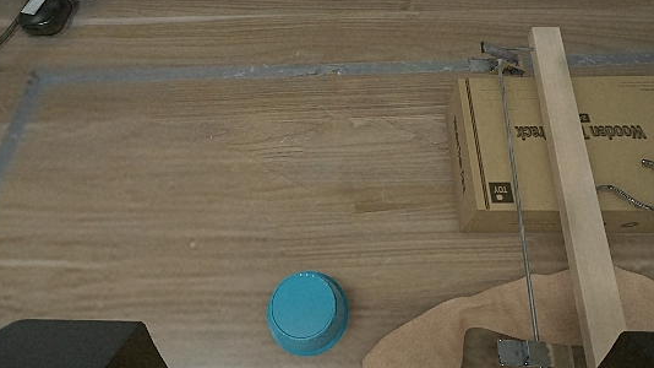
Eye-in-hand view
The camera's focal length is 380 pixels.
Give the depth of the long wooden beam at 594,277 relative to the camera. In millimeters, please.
278 mm
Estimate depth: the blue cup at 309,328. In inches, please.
12.1 in
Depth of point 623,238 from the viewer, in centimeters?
36.2 cm
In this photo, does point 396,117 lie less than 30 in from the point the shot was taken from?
yes
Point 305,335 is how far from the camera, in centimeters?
30.5 cm
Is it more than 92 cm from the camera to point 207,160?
no
